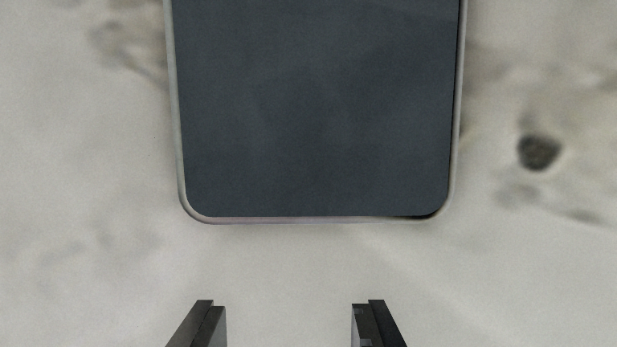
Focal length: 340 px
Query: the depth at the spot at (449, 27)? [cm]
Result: About 8.8 cm from the camera.
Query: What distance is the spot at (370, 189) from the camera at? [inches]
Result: I'd estimate 3.8 in.
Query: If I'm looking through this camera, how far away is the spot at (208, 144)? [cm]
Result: Somewhere near 9.4 cm.
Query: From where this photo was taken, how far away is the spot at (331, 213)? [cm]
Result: Maybe 9.7 cm.
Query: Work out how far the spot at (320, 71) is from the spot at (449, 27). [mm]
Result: Around 35 mm.
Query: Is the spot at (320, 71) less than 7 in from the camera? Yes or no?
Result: Yes
